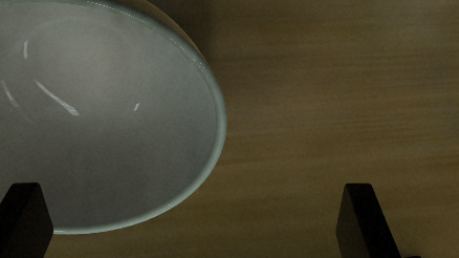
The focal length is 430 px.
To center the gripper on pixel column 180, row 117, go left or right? Left.
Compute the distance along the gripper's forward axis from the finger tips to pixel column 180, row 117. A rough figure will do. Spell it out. Eight centimetres.
